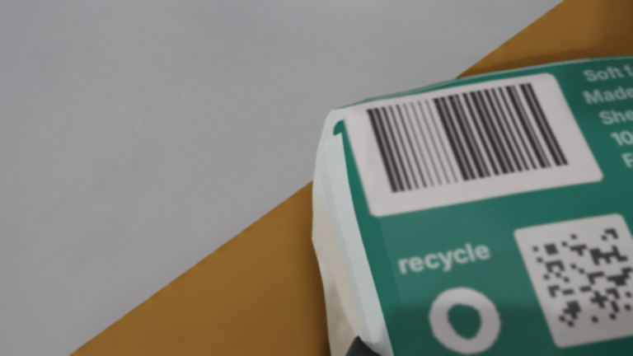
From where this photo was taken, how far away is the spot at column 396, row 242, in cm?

10.4 centimetres

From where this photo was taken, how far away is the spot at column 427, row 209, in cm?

10.7 centimetres

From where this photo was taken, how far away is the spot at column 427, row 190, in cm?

10.9 centimetres

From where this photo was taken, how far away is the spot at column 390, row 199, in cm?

10.8 centimetres

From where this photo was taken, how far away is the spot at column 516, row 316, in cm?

9.8 centimetres

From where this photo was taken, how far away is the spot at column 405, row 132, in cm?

11.5 centimetres

